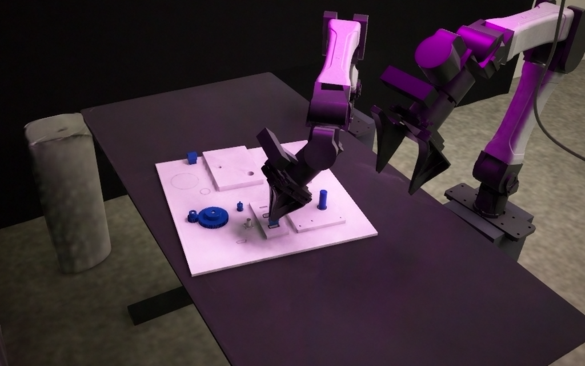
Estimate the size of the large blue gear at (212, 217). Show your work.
Real size ≈ 6.2 cm
Edge pixels: (197, 217), (228, 217)
Apparent size = 228 − 197 = 31 px
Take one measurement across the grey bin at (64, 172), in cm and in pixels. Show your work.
Real size ≈ 20.5 cm
Edge pixels: (40, 200), (100, 184)
Apparent size = √((100 − 40)² + (200 − 184)²) = 62 px
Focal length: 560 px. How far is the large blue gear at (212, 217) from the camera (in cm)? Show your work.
Distance from the camera = focal length × real size / apparent size = 560 × 6.2 / 31 = 112.0 cm
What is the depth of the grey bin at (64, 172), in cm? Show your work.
Distance from the camera = focal length × real size / apparent size = 560 × 20.5 / 62 = 185.2 cm
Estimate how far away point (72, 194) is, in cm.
190.0
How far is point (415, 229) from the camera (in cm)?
117.5
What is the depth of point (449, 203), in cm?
126.0
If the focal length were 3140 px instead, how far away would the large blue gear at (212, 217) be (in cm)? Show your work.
Distance from the camera = focal length × real size / apparent size = 3140 × 6.2 / 31 = 628.0 cm
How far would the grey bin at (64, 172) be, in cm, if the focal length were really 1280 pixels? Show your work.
Distance from the camera = focal length × real size / apparent size = 1280 × 20.5 / 62 = 423.2 cm
